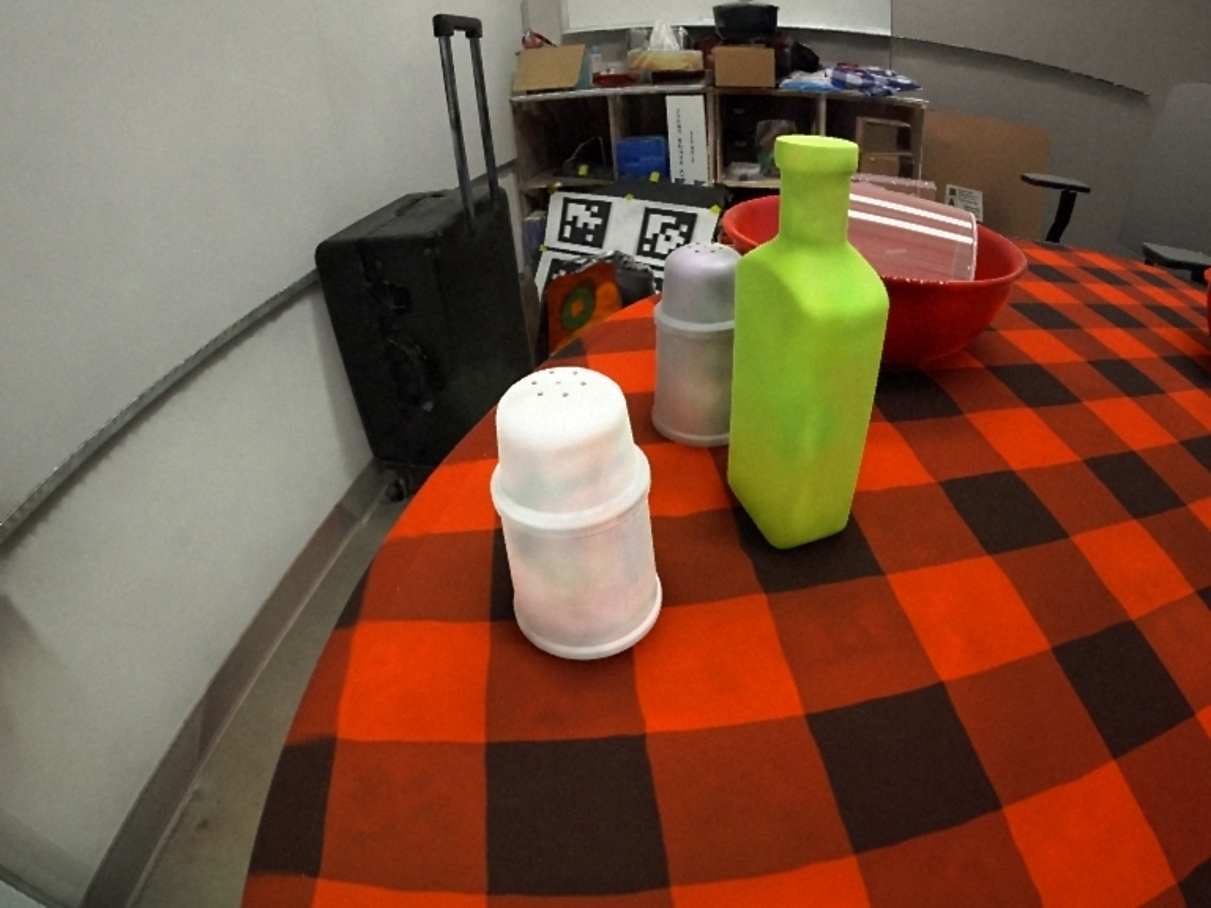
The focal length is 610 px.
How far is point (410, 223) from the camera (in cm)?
109.6
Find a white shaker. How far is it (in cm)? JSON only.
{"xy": [582, 435], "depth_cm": 12.4}
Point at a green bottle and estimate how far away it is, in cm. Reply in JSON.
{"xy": [825, 344], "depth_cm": 14.2}
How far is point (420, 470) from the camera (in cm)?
148.1
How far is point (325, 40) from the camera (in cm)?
95.2
